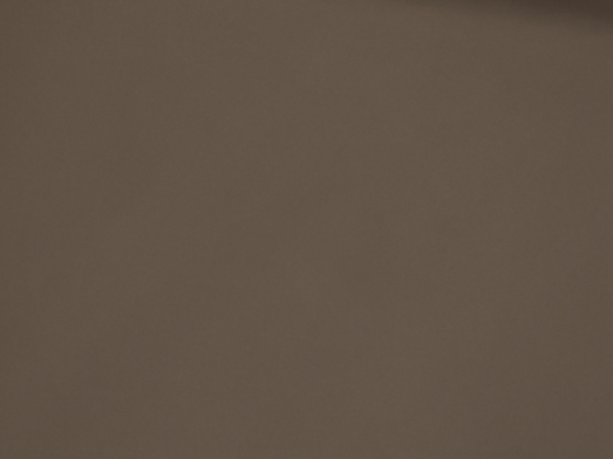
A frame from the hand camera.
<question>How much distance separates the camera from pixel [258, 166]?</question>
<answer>Approximately 31.7 cm.</answer>
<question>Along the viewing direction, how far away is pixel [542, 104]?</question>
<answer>Roughly 28.7 cm from the viewpoint.</answer>
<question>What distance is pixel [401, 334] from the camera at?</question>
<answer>About 28.5 cm.</answer>
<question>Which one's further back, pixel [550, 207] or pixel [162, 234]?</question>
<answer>Farther: pixel [162, 234]</answer>
